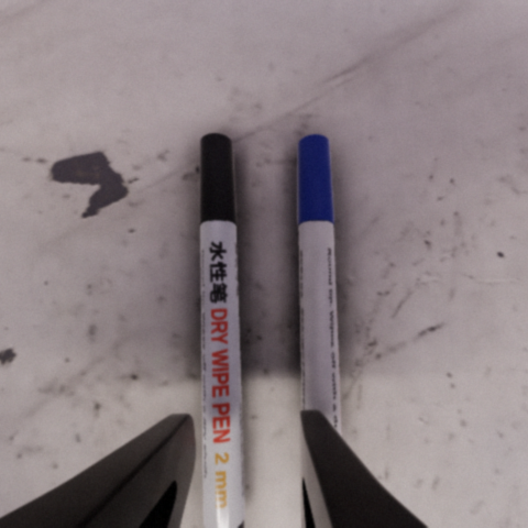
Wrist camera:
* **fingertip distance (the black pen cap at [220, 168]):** 86 millimeters
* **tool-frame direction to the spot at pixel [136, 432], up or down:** down
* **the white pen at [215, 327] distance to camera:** 91 millimeters
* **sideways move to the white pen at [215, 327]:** left 12 millimeters
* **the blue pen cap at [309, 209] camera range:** 99 millimeters
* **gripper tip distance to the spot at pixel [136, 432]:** 51 millimeters
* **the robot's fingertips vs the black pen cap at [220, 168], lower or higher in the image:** lower
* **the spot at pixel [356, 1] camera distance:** 132 millimeters
